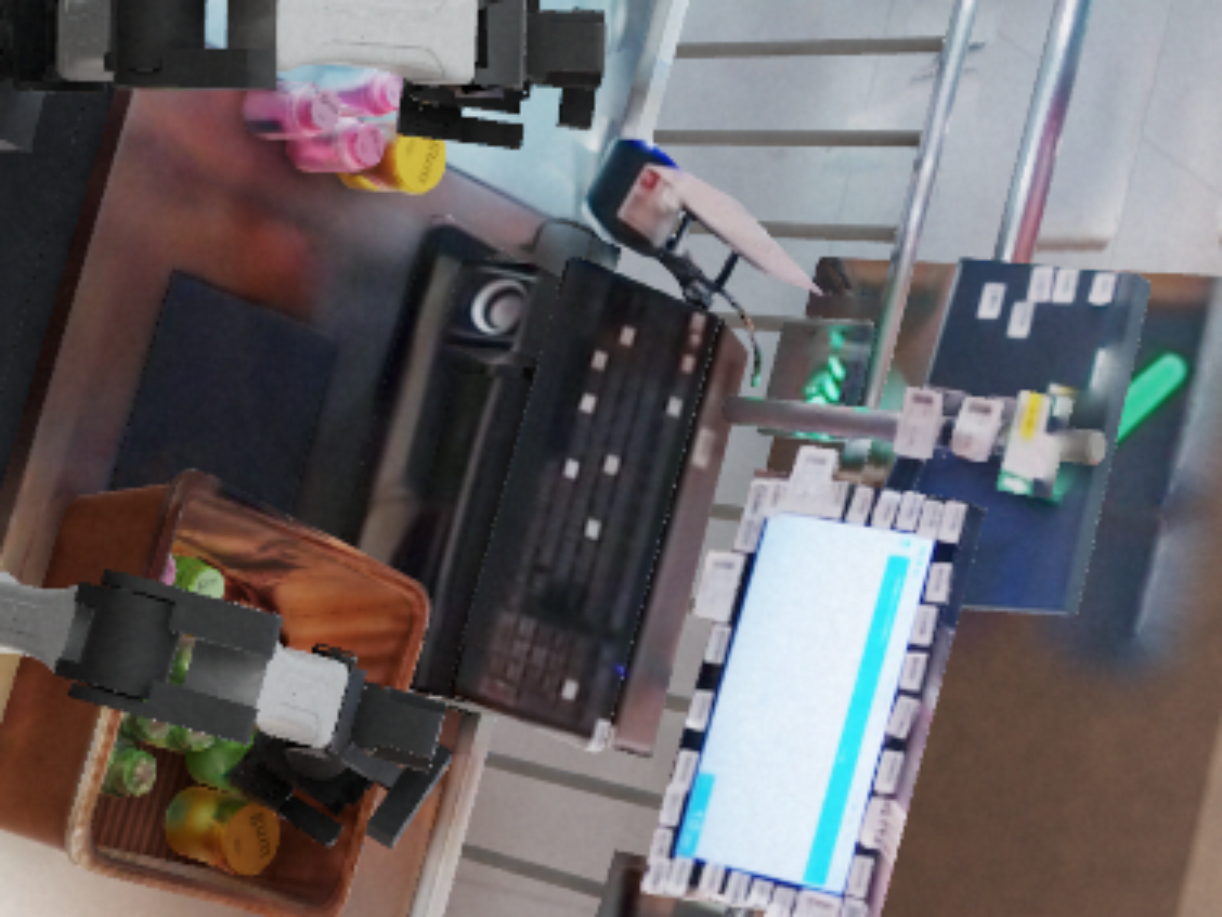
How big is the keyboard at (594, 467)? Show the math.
Actual size ≈ 40.0 cm
Endpoints: (524, 724), (645, 283)
Apparent size = sqrt((645 - 524)^2 + (724 - 283)^2) = 457 px
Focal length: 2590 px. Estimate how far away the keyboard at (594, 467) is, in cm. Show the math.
Distance from the camera = focal length * actual size / apparent size = 2590 * 40.0 / 457 = 226.7 cm
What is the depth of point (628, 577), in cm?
227.7
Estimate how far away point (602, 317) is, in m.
2.25
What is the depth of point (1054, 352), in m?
2.17
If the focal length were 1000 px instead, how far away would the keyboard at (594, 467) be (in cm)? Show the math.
Distance from the camera = focal length * actual size / apparent size = 1000 * 40.0 / 457 = 87.5 cm
